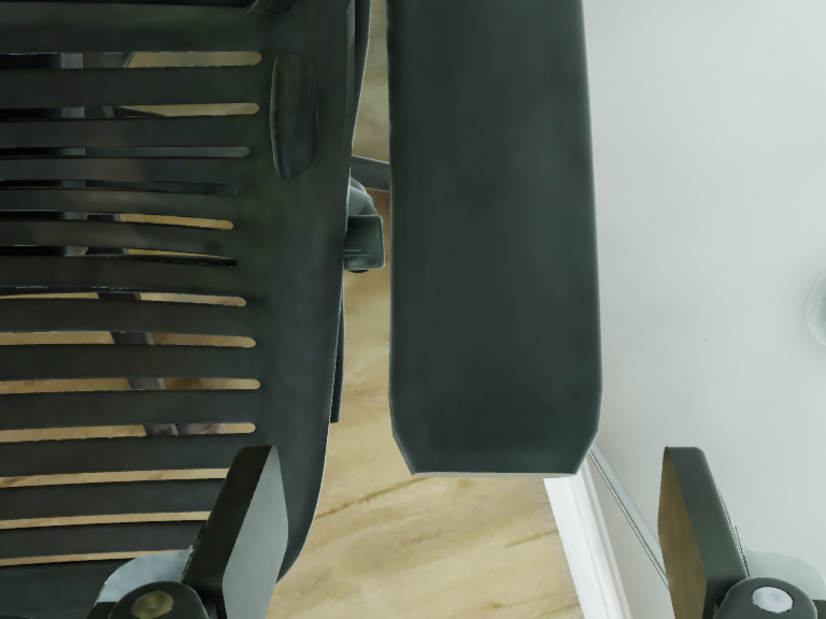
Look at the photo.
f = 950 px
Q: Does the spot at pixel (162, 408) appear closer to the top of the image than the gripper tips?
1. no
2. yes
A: 2
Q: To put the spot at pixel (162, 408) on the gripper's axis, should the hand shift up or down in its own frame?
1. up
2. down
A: 2
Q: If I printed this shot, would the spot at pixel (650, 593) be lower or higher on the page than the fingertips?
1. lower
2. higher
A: 1
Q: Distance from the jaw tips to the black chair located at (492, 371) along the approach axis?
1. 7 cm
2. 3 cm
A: 2
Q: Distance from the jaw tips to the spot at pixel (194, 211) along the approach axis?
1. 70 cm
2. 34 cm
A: 2
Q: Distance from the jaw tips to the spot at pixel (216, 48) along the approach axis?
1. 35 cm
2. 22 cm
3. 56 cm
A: 1
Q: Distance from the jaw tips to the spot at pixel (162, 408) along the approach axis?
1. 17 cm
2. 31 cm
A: 2
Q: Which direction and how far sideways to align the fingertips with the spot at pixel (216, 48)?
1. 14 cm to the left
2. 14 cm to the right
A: 1
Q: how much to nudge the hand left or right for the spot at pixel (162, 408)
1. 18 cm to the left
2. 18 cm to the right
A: 1
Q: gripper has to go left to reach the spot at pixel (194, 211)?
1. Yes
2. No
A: 1
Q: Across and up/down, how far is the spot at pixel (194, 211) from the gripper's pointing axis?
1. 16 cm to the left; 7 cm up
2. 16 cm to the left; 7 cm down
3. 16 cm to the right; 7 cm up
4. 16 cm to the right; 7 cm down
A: 2
